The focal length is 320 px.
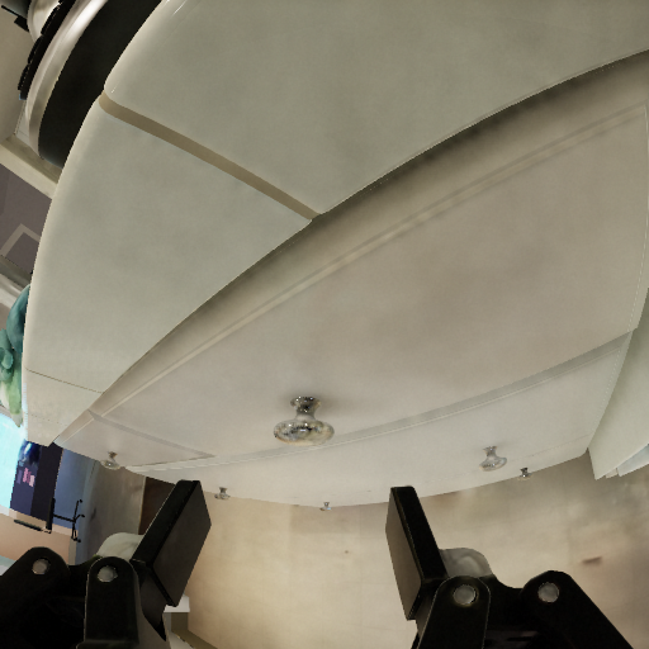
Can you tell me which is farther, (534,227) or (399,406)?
(399,406)

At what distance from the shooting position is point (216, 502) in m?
1.348

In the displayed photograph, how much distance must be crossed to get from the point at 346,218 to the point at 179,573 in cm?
10.6

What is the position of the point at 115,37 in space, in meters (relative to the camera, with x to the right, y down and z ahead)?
(-0.072, -0.099, 0.062)

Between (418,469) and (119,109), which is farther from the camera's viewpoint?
(418,469)

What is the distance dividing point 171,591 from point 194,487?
0.034m

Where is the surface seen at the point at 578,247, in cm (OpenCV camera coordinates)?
(8.0, -2.4, 7.7)

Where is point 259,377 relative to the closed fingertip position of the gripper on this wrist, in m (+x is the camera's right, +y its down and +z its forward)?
(-0.020, -0.034, 0.048)

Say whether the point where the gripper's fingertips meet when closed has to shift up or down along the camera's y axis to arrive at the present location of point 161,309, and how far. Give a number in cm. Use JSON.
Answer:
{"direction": "up", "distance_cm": 6.2}

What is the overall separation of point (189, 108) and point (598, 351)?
214 mm

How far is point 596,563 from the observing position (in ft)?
1.303

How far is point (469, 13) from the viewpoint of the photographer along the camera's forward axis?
28mm

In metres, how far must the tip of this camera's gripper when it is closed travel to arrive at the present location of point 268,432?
0.126

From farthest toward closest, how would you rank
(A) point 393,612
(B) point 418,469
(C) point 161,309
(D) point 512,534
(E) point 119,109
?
(A) point 393,612 → (D) point 512,534 → (B) point 418,469 → (C) point 161,309 → (E) point 119,109

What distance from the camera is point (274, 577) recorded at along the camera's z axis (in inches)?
37.01

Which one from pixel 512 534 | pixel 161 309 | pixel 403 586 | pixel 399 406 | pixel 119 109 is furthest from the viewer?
pixel 512 534

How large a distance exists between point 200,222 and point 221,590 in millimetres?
1627

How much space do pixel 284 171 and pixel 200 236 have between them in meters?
0.024

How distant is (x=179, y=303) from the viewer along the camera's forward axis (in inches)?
3.35

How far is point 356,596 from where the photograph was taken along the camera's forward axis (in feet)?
2.406

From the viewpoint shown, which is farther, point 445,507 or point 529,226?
point 445,507

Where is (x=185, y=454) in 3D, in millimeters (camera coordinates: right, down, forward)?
(-153, 143, 311)

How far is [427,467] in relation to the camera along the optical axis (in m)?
0.342

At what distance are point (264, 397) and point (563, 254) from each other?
147 millimetres

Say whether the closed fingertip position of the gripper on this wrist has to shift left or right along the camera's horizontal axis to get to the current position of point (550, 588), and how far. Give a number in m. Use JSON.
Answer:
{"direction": "right", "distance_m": 0.056}

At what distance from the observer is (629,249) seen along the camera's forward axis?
74 millimetres

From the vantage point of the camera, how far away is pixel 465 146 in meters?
0.061
